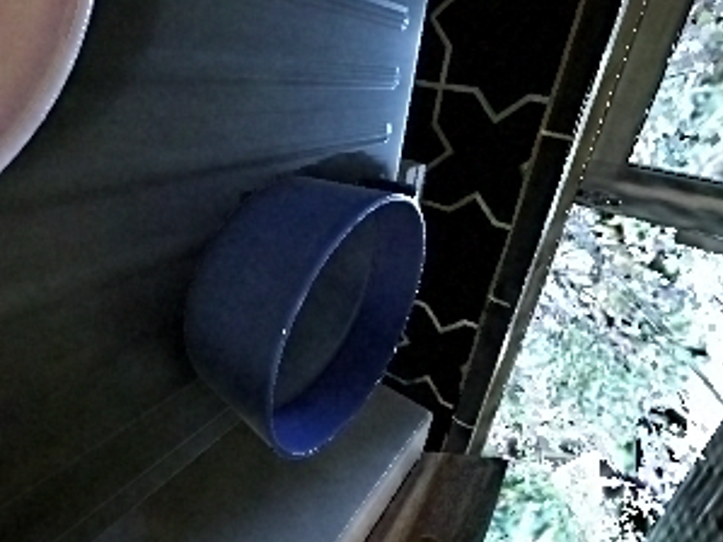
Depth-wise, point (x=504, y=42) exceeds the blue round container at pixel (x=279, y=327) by 21 cm.
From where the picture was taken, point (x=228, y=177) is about 14 cm away.
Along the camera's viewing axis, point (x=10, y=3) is 5 cm out.
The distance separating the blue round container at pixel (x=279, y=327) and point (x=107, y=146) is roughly 7 cm.
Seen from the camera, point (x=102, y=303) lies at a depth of 12 cm.
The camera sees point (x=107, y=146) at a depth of 10 cm.
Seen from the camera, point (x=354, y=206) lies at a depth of 13 cm.
